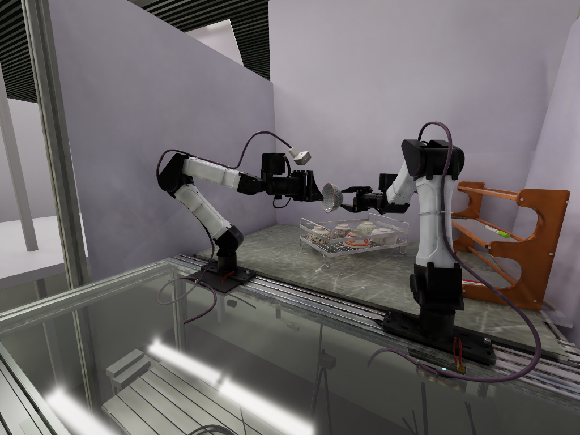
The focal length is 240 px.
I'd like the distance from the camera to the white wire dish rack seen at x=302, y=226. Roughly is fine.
About 105 cm
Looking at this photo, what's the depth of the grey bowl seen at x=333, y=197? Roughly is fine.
About 96 cm
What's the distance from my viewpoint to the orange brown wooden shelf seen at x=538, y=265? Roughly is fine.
About 61 cm
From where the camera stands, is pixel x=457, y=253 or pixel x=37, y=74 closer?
Pixel x=37, y=74
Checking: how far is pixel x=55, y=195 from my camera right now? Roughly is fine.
About 65 cm
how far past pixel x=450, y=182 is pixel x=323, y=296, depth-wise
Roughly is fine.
About 18 cm
